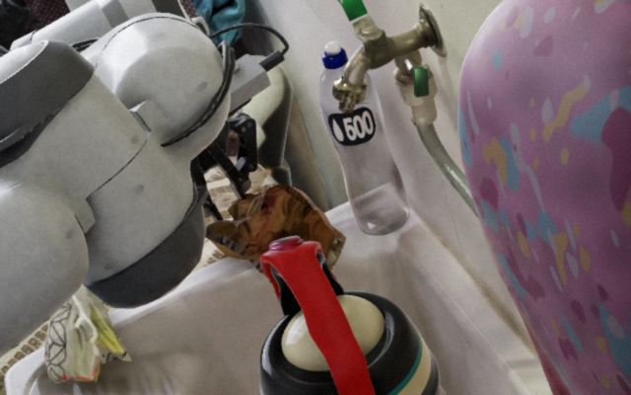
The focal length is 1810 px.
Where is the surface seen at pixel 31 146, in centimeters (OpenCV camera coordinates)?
(-20.4, -3.6, 129.9)

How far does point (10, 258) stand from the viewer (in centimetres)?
125.0

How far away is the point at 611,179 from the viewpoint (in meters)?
0.958

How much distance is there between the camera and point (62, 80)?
1.313 meters

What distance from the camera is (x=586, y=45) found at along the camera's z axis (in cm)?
99.8

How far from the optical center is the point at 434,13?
4.808 ft

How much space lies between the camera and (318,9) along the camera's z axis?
73.85 inches

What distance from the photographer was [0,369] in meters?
2.039

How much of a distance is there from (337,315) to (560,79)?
0.552m

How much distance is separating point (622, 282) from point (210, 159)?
980 mm

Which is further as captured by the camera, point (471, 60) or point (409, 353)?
point (409, 353)

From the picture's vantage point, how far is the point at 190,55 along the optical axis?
4.585ft

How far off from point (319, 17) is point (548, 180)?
905 mm

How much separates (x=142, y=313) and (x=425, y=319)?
0.953 ft

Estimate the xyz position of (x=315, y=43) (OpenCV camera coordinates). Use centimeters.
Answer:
(0.1, -16.7, 197.1)

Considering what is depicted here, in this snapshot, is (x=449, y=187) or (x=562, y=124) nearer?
(x=562, y=124)

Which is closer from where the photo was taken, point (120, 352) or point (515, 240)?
point (515, 240)
